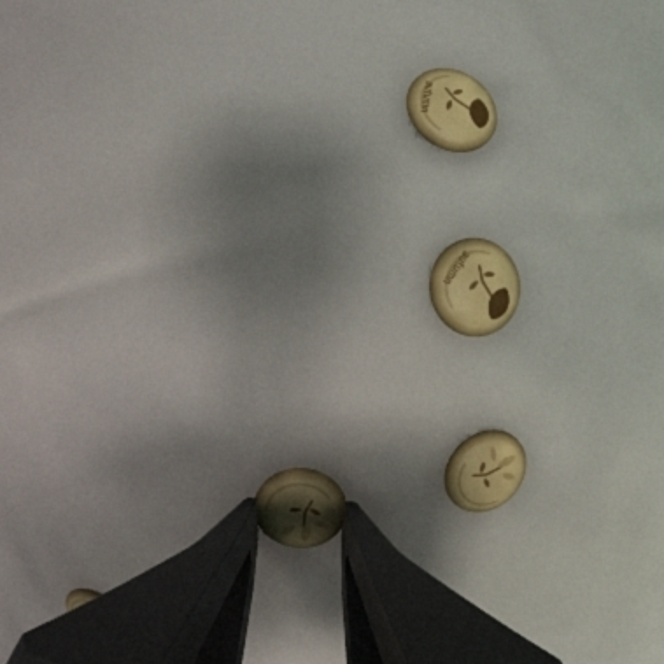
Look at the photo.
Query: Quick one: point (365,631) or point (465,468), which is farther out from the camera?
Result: Point (465,468)
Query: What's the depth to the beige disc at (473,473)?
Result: About 10.4 centimetres
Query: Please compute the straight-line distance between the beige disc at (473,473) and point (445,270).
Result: About 5.4 centimetres
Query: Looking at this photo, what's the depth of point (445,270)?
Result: About 9.9 centimetres
